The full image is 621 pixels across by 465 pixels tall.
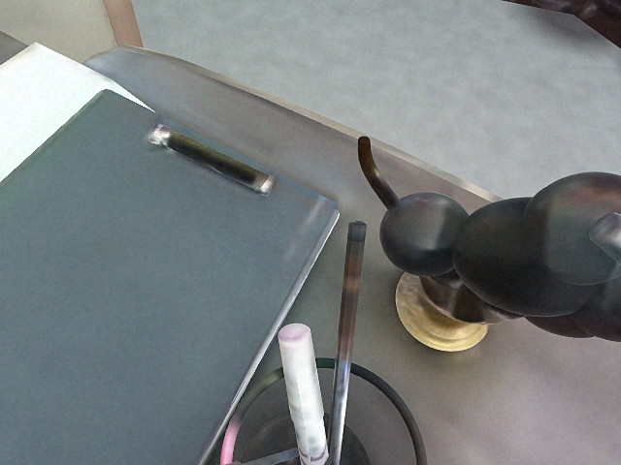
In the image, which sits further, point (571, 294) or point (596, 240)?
point (571, 294)

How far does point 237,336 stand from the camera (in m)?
0.31

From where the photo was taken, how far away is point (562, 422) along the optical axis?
0.31 meters

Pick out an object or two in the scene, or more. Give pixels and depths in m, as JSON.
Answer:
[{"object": "dark brown ornament", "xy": [526, 253], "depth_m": 0.221}, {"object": "white marker", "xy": [311, 430], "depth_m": 0.220}, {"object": "long dark pencil", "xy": [345, 328], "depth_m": 0.208}]

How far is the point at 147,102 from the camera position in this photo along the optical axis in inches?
16.57

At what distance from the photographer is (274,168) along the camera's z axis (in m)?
0.40

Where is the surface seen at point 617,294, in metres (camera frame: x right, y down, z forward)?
(0.144, 0.029, 0.219)

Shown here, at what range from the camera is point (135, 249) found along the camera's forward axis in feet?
1.11

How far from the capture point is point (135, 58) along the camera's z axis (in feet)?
1.47

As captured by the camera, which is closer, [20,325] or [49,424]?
[49,424]

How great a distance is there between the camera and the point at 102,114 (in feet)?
1.30

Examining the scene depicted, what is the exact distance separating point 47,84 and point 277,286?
0.935 feet

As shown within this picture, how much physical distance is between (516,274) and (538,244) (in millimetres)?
20

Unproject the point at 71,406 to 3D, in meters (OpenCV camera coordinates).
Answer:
(-0.144, 0.105, 0.281)

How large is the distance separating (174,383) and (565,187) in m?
0.24

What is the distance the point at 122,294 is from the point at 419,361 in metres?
0.21

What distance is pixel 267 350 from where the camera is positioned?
316 mm

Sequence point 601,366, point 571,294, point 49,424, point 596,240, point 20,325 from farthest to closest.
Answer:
1. point 601,366
2. point 20,325
3. point 49,424
4. point 571,294
5. point 596,240
